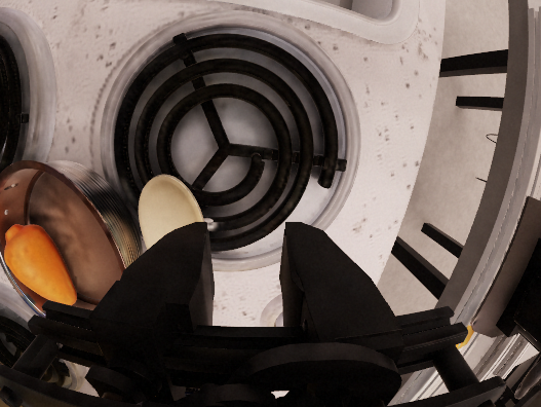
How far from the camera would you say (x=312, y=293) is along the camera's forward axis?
0.05 m

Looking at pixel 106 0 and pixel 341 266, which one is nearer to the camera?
pixel 341 266

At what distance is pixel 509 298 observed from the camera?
0.547 feet

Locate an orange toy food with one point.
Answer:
(42, 267)

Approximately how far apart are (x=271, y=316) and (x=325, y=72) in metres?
0.14

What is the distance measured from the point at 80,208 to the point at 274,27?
13.1 centimetres

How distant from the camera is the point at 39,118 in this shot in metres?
0.10

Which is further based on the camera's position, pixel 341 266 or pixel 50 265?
pixel 50 265

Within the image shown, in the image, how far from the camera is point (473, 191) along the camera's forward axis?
88.2 cm

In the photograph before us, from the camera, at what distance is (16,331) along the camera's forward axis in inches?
5.34

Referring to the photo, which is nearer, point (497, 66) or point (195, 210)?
point (195, 210)

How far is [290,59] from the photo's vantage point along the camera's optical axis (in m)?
0.11

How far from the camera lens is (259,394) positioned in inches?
1.29

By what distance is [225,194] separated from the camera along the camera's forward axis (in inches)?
4.82

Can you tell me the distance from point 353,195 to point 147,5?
0.15 meters

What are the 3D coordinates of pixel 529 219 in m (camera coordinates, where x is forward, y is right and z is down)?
(0.141, 0.190, 0.015)

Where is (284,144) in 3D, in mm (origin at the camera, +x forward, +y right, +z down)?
(117, 6, -25)

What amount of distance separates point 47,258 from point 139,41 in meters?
0.12
